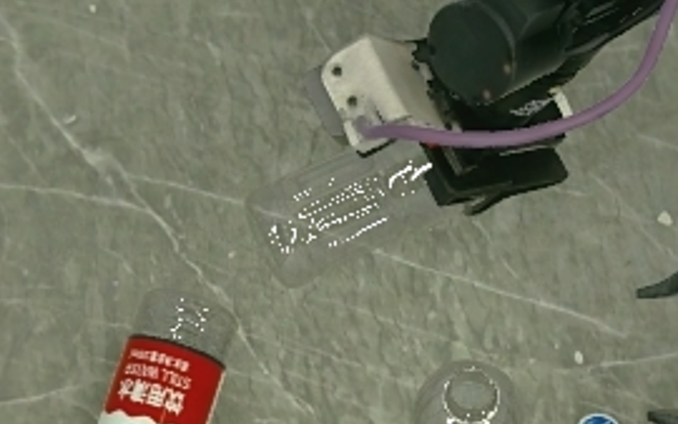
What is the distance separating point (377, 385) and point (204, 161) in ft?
0.602

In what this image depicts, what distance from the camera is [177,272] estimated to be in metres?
1.597

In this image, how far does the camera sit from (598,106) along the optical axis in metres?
1.237

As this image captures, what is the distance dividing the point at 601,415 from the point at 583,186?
153 mm

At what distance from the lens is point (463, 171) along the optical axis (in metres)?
1.404

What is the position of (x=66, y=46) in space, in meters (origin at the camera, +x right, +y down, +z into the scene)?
(-0.176, -0.107, 1.644)

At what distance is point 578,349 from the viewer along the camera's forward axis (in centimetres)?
157.7

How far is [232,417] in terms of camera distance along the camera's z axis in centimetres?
156.8

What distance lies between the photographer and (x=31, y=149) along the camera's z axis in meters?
1.623

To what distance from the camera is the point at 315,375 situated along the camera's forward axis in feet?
5.169

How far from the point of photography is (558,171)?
146.5cm

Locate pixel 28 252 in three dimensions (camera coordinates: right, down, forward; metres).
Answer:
(-0.195, 0.025, 1.603)

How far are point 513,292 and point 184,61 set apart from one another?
0.261 metres
